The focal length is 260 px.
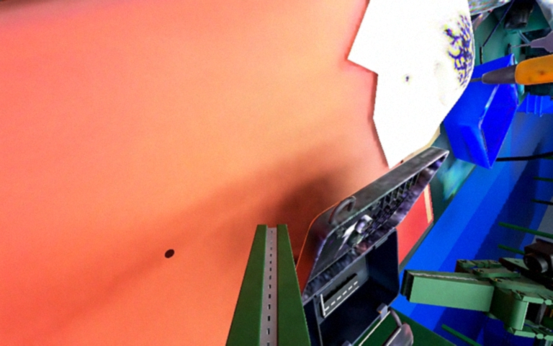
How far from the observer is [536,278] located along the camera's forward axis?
0.834ft

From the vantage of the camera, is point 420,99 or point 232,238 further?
point 420,99

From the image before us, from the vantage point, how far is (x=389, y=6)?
0.741 feet

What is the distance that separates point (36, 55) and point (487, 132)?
1.576ft

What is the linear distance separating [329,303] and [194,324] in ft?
0.388

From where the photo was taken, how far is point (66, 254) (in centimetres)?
12.0

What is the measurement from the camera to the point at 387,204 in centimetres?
18.9

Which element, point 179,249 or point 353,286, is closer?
point 179,249

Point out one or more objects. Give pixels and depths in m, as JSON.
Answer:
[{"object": "thin black strip", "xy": [343, 293], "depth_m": 0.240}, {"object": "grey cylindrical dispenser", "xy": [541, 42], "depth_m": 0.220}, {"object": "black cable", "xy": [549, 154], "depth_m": 0.366}, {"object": "white paper", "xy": [435, 64], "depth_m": 0.232}]

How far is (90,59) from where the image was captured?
0.374ft

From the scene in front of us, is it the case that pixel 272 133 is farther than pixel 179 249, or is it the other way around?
pixel 272 133

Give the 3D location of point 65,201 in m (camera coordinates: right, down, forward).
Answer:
(-0.093, 0.013, 0.117)

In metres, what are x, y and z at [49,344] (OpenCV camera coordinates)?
(-0.105, 0.079, 0.122)

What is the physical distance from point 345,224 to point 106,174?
0.126m

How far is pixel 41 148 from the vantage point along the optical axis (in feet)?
0.358

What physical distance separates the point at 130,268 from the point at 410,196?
0.195m

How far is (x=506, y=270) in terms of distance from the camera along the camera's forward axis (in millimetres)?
262

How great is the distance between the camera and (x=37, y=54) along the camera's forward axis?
104 mm
